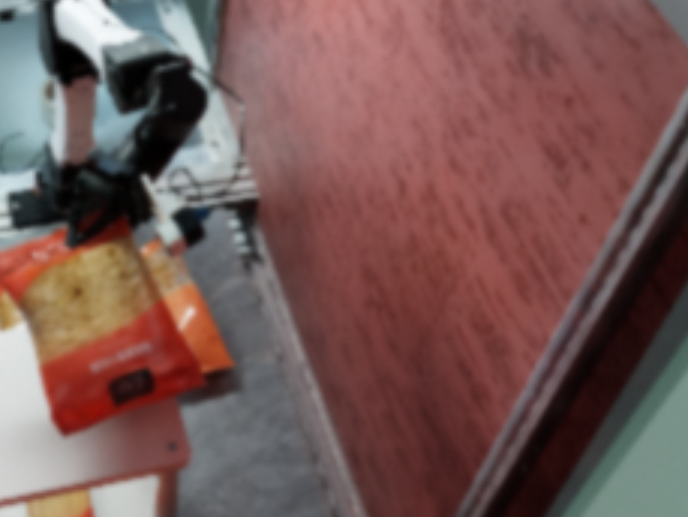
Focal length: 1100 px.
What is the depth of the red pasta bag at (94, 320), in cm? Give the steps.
Physical size ≈ 20.9 cm
Edge pixels: (57, 231), (132, 408)
Size in pixels = √((132 − 57)² + (408 − 231)²) = 192 px
Depth = focal length × physical size / size in pixels = 1100 × 20.9 / 192 = 119.7 cm
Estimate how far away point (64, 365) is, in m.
1.120
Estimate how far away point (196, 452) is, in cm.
152.2
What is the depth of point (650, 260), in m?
0.805
